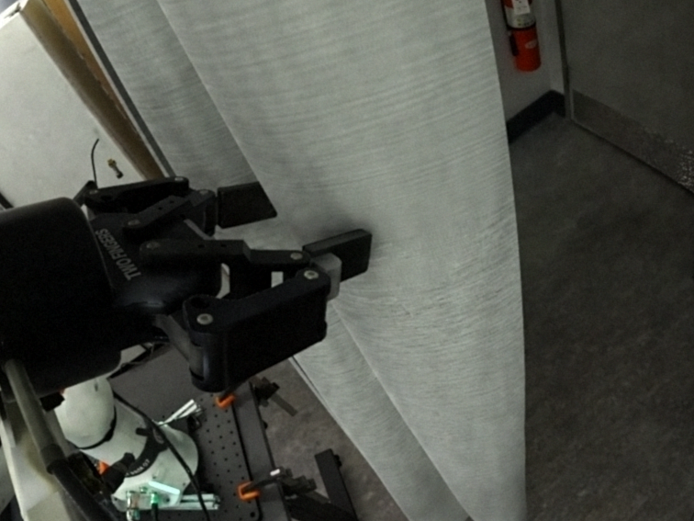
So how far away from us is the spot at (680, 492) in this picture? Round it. 131 centimeters.
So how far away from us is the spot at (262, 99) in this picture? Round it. 18 centimeters.
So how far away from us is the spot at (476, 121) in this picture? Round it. 19 centimeters.
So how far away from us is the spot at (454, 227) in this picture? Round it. 24 centimeters.
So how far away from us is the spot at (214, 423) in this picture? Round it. 96 centimeters.
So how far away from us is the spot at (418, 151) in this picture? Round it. 20 centimeters.
